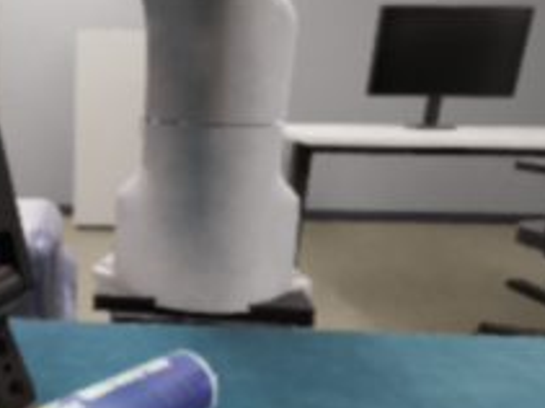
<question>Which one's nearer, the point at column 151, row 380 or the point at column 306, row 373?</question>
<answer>The point at column 151, row 380.</answer>
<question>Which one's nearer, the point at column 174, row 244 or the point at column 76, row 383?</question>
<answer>The point at column 76, row 383.</answer>
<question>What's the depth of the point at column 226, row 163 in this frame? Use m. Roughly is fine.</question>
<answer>0.46 meters.</answer>
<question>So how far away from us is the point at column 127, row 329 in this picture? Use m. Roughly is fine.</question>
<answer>0.43 meters.</answer>
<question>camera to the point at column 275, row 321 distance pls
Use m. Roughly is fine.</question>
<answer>0.48 meters.</answer>
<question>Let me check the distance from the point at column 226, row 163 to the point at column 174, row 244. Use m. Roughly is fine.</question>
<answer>0.07 meters.</answer>
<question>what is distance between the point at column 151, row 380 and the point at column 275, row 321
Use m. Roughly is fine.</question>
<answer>0.21 meters.</answer>
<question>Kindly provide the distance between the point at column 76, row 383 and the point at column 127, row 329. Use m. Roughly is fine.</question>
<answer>0.09 meters.</answer>
